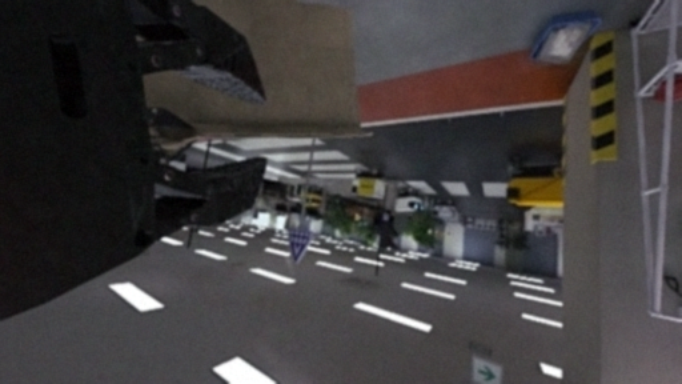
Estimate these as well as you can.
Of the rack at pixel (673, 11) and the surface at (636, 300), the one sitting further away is the surface at (636, 300).
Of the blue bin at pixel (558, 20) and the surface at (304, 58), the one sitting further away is the blue bin at pixel (558, 20).
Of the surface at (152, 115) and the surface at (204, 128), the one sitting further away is the surface at (204, 128).
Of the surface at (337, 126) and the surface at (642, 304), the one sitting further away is the surface at (642, 304).
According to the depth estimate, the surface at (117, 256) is 2.5 in from the camera.
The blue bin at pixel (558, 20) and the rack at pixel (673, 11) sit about 17.0 in from each other.
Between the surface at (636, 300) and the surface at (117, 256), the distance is 79.3 in.
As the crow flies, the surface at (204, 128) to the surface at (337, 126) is 8.9 in.
